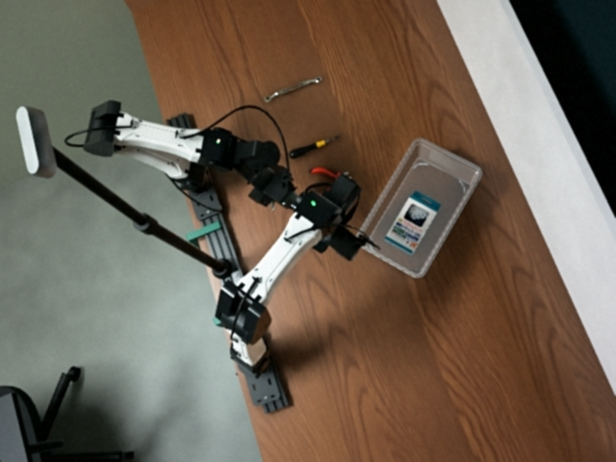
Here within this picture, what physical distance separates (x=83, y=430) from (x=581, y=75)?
6.690 ft

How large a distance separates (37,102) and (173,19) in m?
0.646

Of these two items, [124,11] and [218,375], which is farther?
[218,375]

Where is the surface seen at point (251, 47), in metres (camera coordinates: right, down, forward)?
(-0.160, -0.522, 1.785)

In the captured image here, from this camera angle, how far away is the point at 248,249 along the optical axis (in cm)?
164.4

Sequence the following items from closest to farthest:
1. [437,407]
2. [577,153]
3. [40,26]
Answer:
[577,153], [437,407], [40,26]

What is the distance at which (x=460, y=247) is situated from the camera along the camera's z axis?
1.573 metres

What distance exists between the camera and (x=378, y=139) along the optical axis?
5.478 ft

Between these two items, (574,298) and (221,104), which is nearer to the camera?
(574,298)

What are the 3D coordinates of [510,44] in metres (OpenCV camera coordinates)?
(0.427, -0.392, 1.321)

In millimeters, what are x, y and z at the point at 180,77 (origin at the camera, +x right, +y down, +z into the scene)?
(-364, -439, 1792)

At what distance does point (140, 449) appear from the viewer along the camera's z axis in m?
2.292

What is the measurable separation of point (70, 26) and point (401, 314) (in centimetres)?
127.5

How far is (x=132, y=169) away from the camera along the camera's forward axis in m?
2.562

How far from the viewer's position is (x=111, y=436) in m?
2.316

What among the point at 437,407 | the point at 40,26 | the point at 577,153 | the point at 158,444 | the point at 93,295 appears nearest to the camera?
the point at 577,153

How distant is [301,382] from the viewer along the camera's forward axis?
1546mm

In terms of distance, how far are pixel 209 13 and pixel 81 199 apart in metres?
1.093

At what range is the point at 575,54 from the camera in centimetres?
142.8

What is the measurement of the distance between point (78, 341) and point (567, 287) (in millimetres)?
1786

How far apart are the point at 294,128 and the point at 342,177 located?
49.4cm

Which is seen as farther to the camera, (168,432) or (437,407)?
(168,432)

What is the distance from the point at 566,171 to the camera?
1266mm
